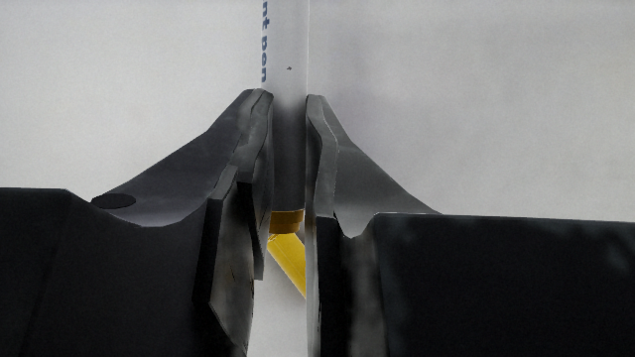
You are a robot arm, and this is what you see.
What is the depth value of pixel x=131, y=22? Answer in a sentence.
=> The depth of pixel x=131, y=22 is 20.7 cm.
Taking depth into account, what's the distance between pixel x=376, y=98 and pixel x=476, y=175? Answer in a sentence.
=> Between pixel x=376, y=98 and pixel x=476, y=175, the distance is 4.9 cm.
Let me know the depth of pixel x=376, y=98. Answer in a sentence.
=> Pixel x=376, y=98 sits 21.2 cm from the camera.
